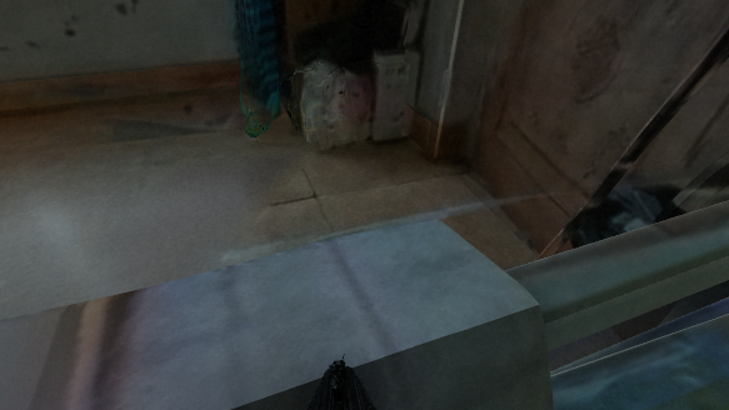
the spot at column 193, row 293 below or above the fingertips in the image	Above.
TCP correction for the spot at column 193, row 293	51 mm to the left / 1 mm up.
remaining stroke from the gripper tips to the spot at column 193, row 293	42 mm.
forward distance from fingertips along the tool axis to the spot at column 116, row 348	19 mm.
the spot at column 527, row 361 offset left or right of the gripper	58 mm to the right.
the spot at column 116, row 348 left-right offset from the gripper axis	67 mm to the left.
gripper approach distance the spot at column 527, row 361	17 mm.
